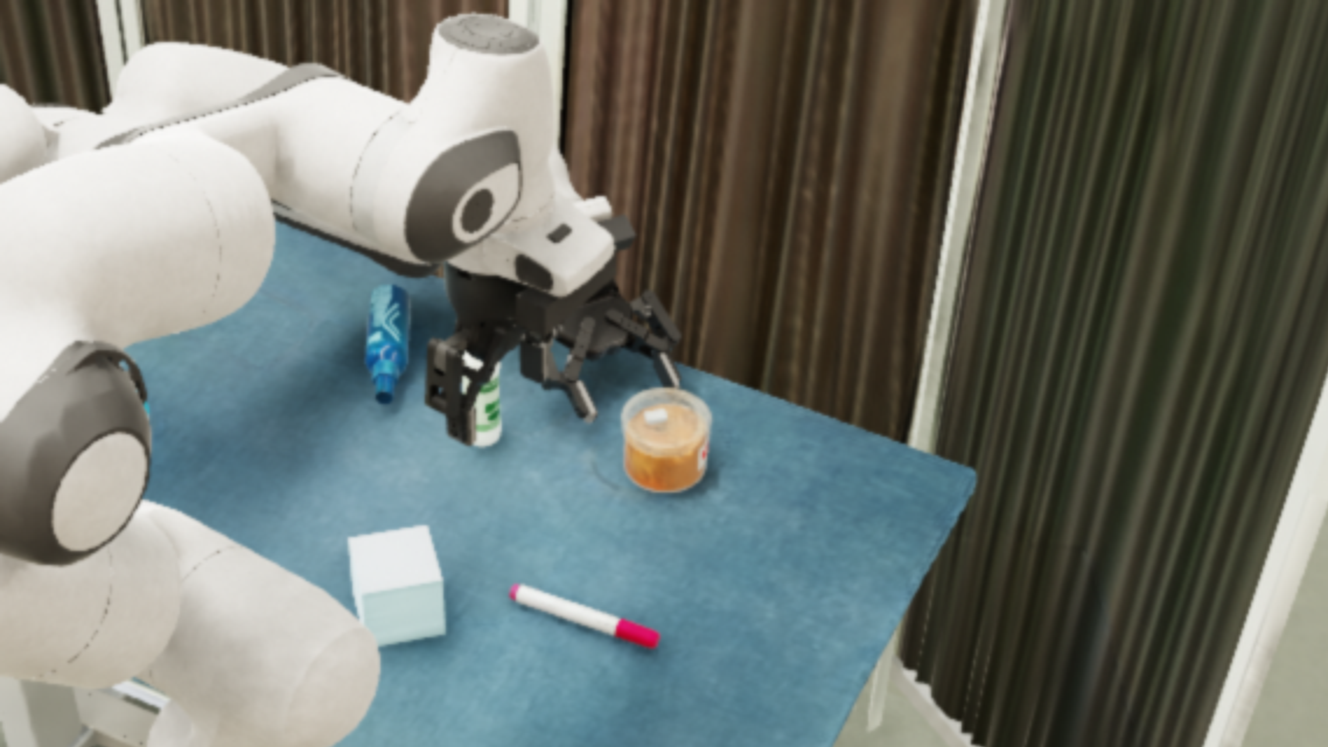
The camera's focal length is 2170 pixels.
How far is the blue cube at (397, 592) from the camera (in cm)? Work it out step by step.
Real span ≈ 9.7 cm
Edge pixels: (388, 532), (406, 641)
Span in the image = √((406 − 388)² + (641 − 532)²) = 110 px
Distance from the camera = focal length × real span ÷ span in the image = 2170 × 9.7 ÷ 110 = 191.4 cm
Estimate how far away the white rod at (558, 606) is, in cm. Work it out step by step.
Real span ≈ 10.1 cm
Edge pixels: (511, 591), (616, 626)
Span in the image = √((616 − 511)² + (626 − 591)²) = 111 px
Distance from the camera = focal length × real span ÷ span in the image = 2170 × 10.1 ÷ 111 = 197.5 cm
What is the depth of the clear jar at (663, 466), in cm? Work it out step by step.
Real span ≈ 7.7 cm
Edge pixels: (623, 464), (704, 469)
Span in the image = √((704 − 623)² + (469 − 464)²) = 81 px
Distance from the camera = focal length × real span ÷ span in the image = 2170 × 7.7 ÷ 81 = 206.3 cm
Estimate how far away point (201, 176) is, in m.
1.215
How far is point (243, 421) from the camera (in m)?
2.094
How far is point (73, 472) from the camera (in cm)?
109.8
